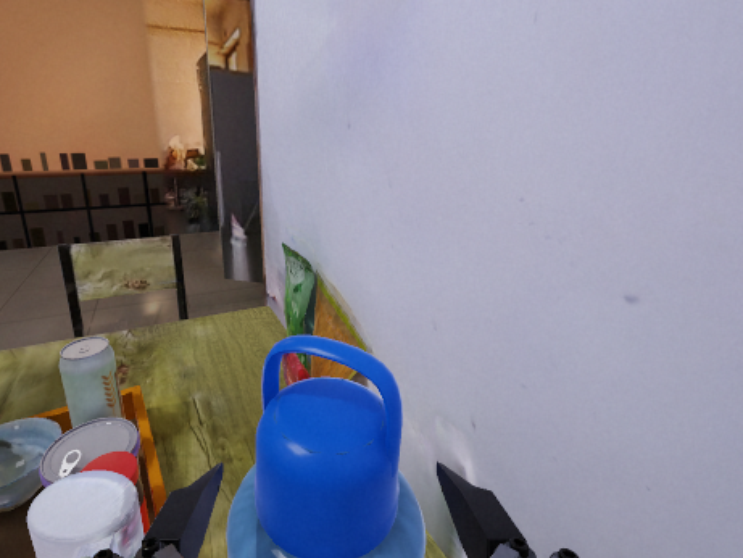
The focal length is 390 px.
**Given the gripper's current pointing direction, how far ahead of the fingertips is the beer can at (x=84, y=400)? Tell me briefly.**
Still 29.9 cm.

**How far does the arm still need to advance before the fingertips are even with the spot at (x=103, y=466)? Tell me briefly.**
Around 19.0 cm forward.

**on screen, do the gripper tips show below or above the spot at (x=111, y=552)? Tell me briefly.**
In the photo, the gripper tips are above the spot at (x=111, y=552).

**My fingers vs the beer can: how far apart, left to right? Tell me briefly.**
Roughly 30.6 cm left.

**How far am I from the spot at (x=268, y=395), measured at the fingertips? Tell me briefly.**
Estimated at 4.2 cm.

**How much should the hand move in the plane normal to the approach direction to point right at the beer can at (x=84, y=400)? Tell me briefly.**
Move the gripper 30.6 cm left and 9.4 cm down.

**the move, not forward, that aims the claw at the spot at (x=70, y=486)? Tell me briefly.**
Correction is 21.1 cm left and 9.4 cm down.

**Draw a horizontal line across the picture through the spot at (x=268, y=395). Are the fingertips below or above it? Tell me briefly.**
In the picture, the fingertips are below the spot at (x=268, y=395).

